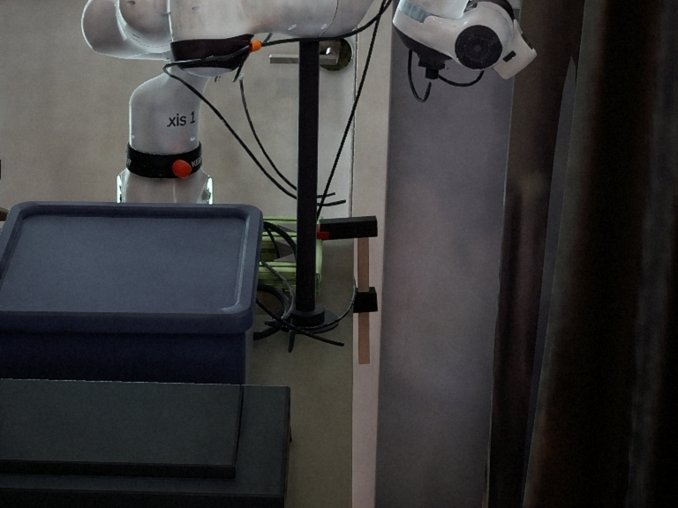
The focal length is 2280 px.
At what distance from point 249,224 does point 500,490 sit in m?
0.993

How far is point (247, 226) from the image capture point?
330.9 cm

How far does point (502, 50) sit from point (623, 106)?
428 millimetres

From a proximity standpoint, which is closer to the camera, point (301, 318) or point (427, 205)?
point (301, 318)

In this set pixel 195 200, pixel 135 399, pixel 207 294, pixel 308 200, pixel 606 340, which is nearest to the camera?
pixel 135 399

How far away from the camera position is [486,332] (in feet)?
13.096

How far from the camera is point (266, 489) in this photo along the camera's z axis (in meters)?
2.705

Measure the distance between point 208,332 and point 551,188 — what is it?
1.050 m

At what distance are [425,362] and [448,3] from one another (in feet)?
2.801

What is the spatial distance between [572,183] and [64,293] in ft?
3.225

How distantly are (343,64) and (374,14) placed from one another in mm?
244

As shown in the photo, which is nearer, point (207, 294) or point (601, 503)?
point (207, 294)

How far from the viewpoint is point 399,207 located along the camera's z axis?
12.927ft

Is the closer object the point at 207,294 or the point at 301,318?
the point at 207,294

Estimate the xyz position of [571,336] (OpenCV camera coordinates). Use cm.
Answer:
(38.6, 13.7, 377.5)

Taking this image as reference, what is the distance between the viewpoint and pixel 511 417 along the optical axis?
402.9 centimetres

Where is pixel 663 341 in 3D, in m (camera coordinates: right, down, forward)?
(0.544, 0.147, 3.812)

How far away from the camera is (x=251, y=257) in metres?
3.186

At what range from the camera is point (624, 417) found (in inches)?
156.99

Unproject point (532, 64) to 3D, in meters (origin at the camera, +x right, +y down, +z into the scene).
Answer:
(0.322, -0.315, 3.783)

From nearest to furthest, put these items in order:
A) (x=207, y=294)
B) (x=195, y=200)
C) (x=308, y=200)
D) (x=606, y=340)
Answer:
(x=207, y=294)
(x=308, y=200)
(x=195, y=200)
(x=606, y=340)

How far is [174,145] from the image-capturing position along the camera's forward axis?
3.552 meters

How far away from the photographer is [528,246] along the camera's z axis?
12.836ft
